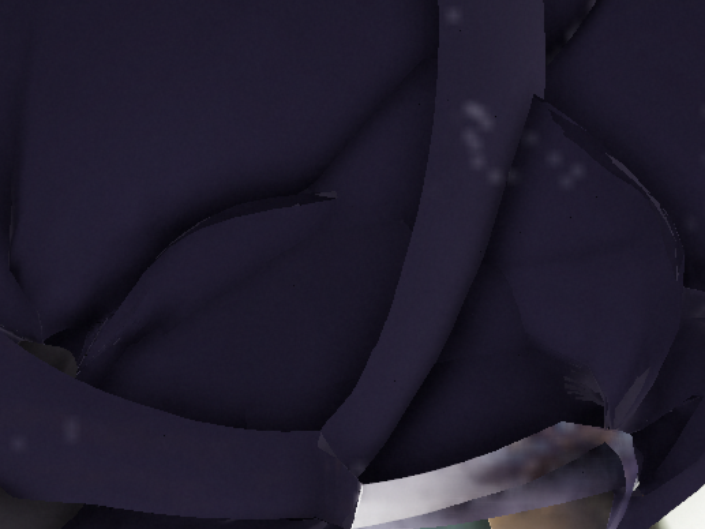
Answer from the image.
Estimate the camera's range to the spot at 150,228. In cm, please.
About 4.0cm.

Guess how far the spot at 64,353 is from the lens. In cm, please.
About 2.8cm.

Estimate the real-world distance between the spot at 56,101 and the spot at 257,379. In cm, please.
About 2.8cm.

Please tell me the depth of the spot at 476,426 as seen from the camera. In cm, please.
About 2.2cm.

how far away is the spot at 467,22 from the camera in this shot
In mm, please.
About 17mm.

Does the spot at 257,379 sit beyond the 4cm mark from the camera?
Nope.

